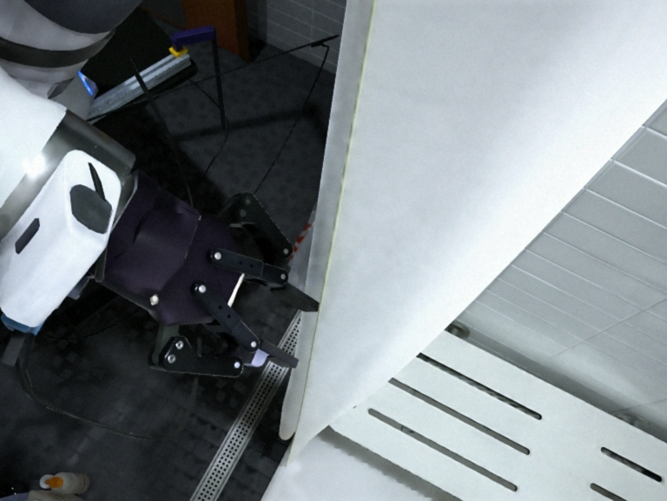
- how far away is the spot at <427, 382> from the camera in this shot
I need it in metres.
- Estimated at 1.384 meters.
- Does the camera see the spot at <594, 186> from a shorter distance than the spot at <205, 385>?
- Yes
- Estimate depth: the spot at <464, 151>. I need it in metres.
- It's roughly 0.196 meters from the lens.
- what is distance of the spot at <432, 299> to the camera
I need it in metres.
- 0.323 meters from the camera.
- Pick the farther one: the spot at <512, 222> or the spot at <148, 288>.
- It's the spot at <148, 288>.
